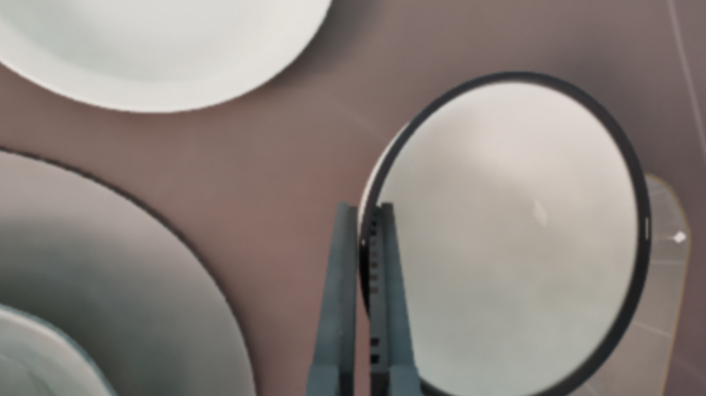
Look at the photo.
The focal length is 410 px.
Would you say point x=269, y=74 is behind point x=255, y=229, depth-wise, from the camera's view?
no
How far is point x=493, y=163 from where the picture was taken? Tell me briefly.
From where the picture was taken, point x=493, y=163 is about 7.2 inches away.
Looking at this photo, what's the depth of point x=441, y=45? Tell me briefly.
In camera coordinates, point x=441, y=45 has a depth of 11.1 inches.
